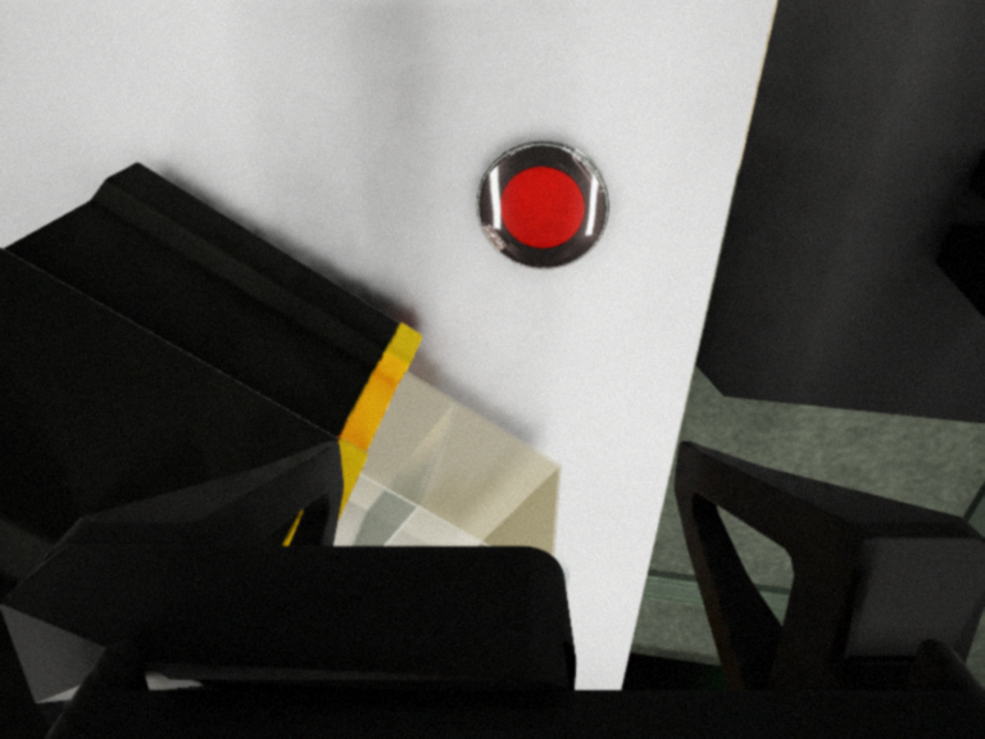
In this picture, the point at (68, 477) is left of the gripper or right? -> Left
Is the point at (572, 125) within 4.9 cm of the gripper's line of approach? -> No
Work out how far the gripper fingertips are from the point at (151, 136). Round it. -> Roughly 28 cm
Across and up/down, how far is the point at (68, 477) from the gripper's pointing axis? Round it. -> 13 cm left / 2 cm down
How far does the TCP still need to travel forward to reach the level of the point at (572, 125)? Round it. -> Roughly 17 cm
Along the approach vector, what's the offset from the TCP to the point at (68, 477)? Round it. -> Roughly 3 cm
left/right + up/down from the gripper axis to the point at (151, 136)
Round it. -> 17 cm left / 6 cm up
